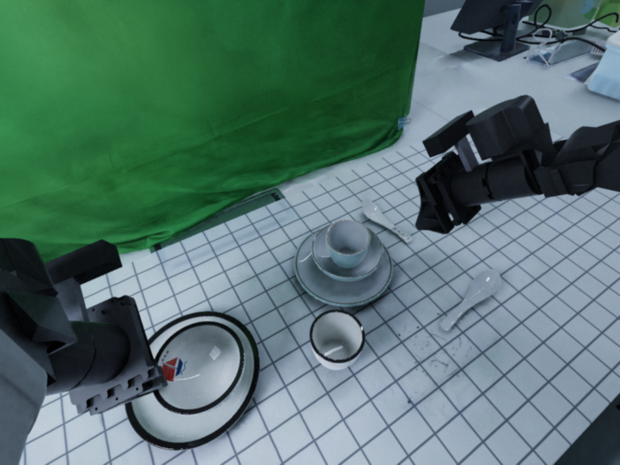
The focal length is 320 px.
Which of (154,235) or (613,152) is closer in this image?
(613,152)

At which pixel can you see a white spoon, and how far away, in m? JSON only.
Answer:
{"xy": [485, 289], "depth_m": 0.568}

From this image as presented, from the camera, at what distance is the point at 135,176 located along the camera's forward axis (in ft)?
2.00

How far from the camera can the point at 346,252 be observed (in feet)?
1.98

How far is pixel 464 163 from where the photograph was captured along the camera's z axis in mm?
459

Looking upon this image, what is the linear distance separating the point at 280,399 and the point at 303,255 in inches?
9.69

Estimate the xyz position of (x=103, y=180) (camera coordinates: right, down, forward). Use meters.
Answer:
(-0.358, -0.090, 0.563)

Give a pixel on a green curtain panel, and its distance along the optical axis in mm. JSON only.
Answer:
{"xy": [313, 78], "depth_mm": 628}

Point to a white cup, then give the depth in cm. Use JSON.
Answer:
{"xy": [335, 348], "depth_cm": 50.4}

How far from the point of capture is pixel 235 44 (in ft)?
1.77

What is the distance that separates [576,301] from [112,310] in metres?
0.70

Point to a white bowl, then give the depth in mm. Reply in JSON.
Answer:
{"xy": [200, 351], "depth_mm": 450}

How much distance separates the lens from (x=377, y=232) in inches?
26.20

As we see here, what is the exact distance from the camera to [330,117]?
0.71 metres

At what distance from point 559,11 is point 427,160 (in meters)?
1.11

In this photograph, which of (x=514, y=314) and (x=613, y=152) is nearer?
(x=613, y=152)

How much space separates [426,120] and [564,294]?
1.901ft

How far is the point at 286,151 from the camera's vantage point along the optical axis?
28.68 inches

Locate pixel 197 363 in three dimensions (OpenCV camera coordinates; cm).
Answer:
(-15.4, 17.9, 44.5)

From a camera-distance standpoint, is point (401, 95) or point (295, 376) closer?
point (295, 376)

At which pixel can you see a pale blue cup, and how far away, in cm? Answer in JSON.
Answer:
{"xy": [357, 239], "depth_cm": 58.6}

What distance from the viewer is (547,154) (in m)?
0.38
